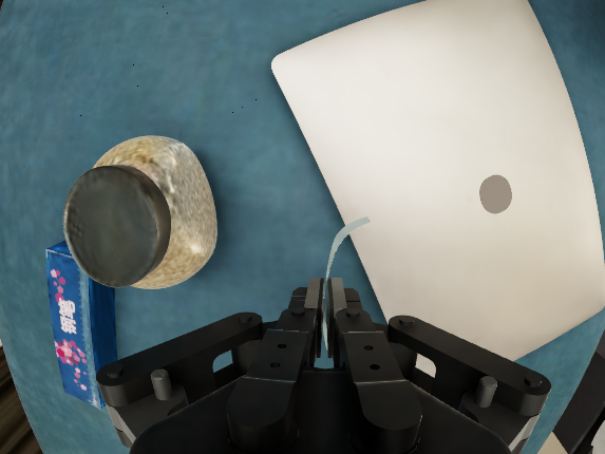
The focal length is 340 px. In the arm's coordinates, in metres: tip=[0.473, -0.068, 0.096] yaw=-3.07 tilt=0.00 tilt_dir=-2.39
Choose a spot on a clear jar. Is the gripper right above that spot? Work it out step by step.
Clear jar: at (188, 225)
Spot straight below the gripper: (325, 249)
Offset right in the image ≈ -0.076 m
Offset up in the image ≈ 0.031 m
Image right, in the arm's axes = (cos(yaw), sin(yaw)) = (cos(-3.07), sin(-3.07)) = (-0.997, -0.072)
Image up, in the arm's axes = (-sin(yaw), cos(yaw)) = (0.072, -0.997)
Move = offset right · image right + offset up · image up = -0.076 · (-0.997, -0.072) + 0.031 · (0.072, -0.997) = (0.078, -0.025) m
Target = tip + move = (0.473, -0.068) + (0.078, -0.025) = (0.551, -0.093) m
Distance to move = √(0.078² + (-0.025)²) = 0.082 m
Lined up (within 0.02 m)? 0.082 ≥ 0.02, so no
